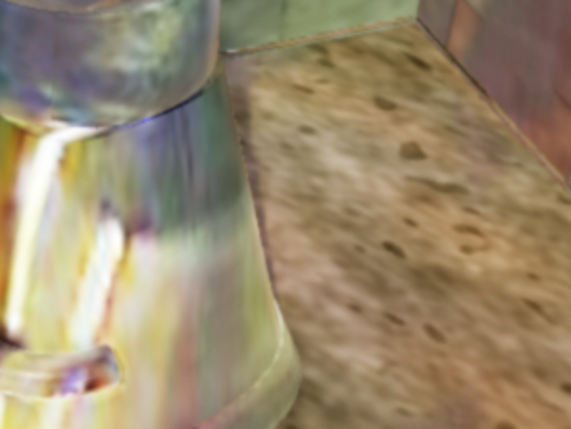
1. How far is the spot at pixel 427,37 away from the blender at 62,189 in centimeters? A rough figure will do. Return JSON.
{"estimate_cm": 32}
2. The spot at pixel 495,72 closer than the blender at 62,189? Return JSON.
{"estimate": false}
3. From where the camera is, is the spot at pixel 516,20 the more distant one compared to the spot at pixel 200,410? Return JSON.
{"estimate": true}
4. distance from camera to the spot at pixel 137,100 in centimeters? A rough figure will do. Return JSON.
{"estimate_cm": 33}
